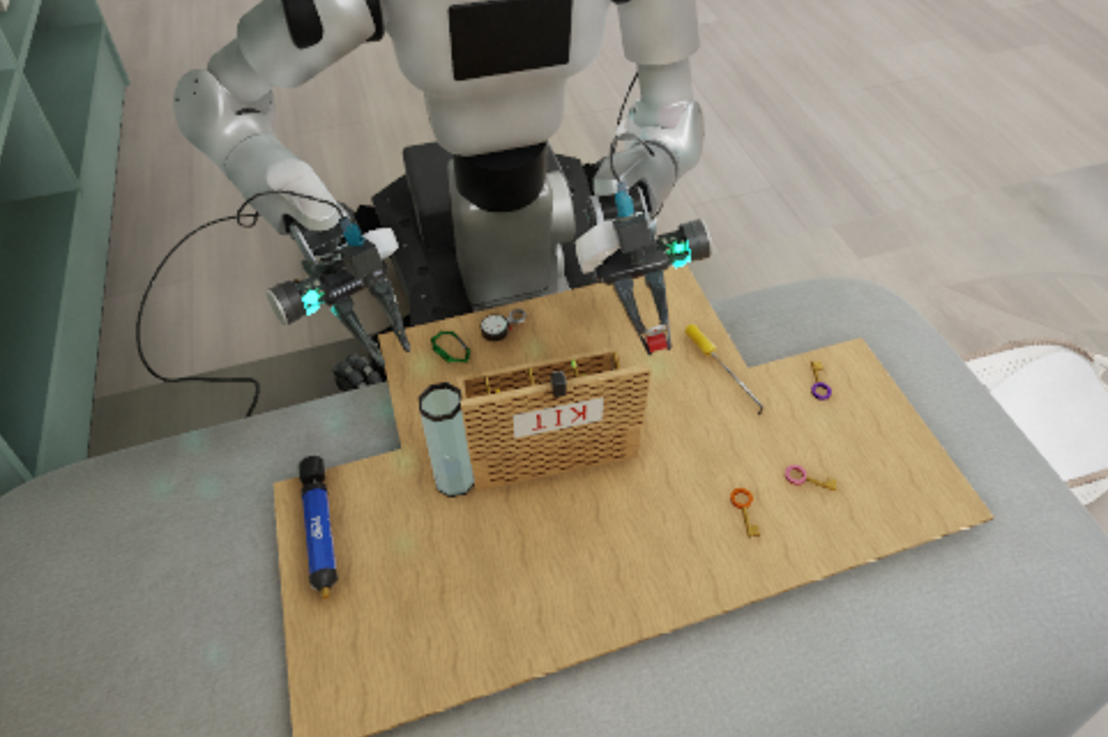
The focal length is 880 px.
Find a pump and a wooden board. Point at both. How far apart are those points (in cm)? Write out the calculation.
Pump: pixel (314, 517), depth ~ 83.1 cm
Wooden board: pixel (542, 544), depth ~ 83.8 cm
Offset in the image plane ~ 21.8 cm
Depth offset = 83.8 - 83.1 = 0.7 cm
Straight-line distance = sqrt(offset in the image plane**2 + depth offset**2) = sqrt(21.8**2 + 0.7**2) = 21.8 cm
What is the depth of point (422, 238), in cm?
147.5
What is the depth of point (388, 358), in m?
1.004
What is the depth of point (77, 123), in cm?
170.5
